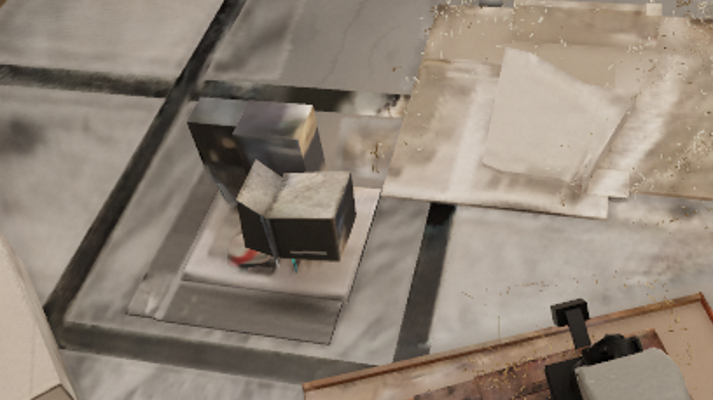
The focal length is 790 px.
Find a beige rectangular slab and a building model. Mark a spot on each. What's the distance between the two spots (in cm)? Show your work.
Beige rectangular slab: pixel (623, 102), depth ≈ 146.5 cm
Building model: pixel (252, 224), depth ≈ 119.4 cm
Gap across the image ≈ 67.0 cm
Depth gap = 146.5 - 119.4 = 27.1 cm
Straight-line distance = sqrt(gap across the image^2 + depth gap^2) = sqrt(67.0^2 + 27.1^2) = 72.3 cm
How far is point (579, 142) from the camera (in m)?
1.423
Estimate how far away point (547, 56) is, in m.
1.628
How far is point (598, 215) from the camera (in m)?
1.342
